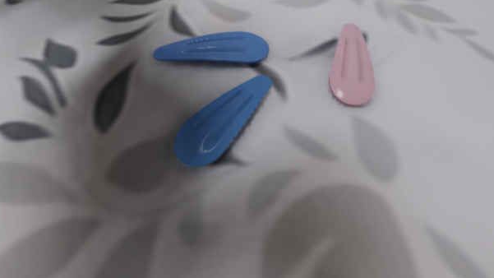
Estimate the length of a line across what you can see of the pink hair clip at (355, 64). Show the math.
Actual span ≈ 1.5 cm
Edges: (332, 64), (372, 64)
Apparent span = 372 - 332 = 40 px
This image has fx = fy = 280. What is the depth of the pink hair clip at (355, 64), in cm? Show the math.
Distance from the camera = focal length · actual span / apparent span = 280 · 1.5 / 40 = 10.5 cm
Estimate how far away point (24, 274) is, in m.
0.07
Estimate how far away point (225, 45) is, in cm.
11.0
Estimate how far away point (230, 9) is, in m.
0.13
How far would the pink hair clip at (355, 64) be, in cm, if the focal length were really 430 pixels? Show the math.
Distance from the camera = focal length · actual span / apparent span = 430 · 1.5 / 40 = 16.1 cm
